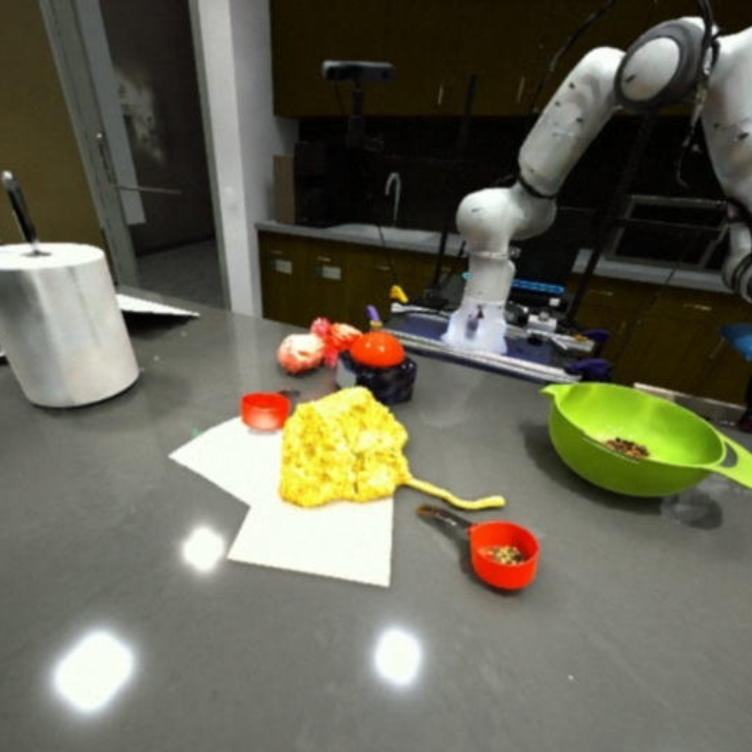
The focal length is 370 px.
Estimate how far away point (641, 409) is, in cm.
54.8
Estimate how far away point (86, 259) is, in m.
0.527
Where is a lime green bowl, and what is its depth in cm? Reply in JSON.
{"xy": [609, 413], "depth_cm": 57.1}
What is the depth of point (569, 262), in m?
1.389
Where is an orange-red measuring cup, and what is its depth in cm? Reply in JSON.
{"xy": [483, 533], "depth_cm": 39.7}
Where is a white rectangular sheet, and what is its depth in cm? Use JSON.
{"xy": [323, 528], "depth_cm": 41.8}
